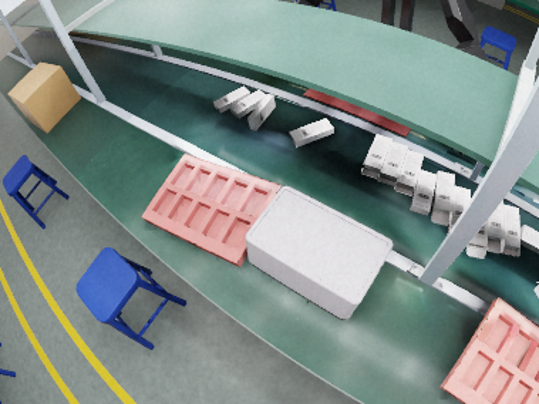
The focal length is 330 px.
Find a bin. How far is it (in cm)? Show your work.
Pixel: (313, 261)
Edges: (259, 216), (372, 284)
Apparent size = √((372 - 259)² + (284 - 216)²) = 132 px
Physical size ≈ 36.1 cm
Depth = focal length · physical size / apparent size = 330 · 36.1 / 132 = 90.2 cm
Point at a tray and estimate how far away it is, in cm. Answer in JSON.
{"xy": [202, 216], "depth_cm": 103.1}
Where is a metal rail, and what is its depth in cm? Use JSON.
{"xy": [443, 161], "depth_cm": 110.1}
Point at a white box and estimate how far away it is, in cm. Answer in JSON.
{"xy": [425, 182], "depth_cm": 103.7}
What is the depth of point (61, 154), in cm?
129.1
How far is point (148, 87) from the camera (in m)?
1.46
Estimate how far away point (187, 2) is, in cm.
95.5
